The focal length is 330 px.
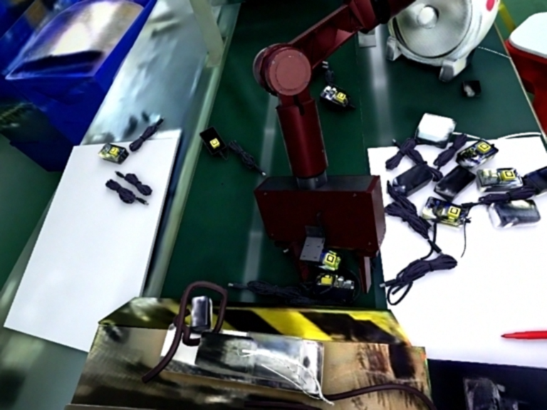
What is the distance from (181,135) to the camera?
0.880 meters

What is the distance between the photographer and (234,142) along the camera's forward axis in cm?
81.6

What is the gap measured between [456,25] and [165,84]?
2.557 ft

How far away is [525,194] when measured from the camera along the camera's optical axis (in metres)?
0.603

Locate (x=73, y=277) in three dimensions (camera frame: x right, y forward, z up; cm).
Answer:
(-41.4, 69.2, -14.9)

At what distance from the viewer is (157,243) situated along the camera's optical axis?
71.1cm

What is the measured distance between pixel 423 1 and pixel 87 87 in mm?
1195

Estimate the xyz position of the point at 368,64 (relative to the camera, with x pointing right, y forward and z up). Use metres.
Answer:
(0.255, 0.898, 0.377)

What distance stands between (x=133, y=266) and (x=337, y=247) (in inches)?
17.37

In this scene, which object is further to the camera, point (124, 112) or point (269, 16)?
point (269, 16)

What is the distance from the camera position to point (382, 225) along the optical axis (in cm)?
42.1

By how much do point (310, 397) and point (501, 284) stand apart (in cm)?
36.3

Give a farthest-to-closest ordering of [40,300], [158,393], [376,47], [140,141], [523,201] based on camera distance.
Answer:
[376,47], [140,141], [40,300], [523,201], [158,393]

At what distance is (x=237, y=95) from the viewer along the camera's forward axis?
3.064ft

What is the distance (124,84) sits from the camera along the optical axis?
105.7 centimetres

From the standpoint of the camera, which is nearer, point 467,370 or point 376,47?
point 467,370

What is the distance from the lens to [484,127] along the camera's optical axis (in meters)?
0.720
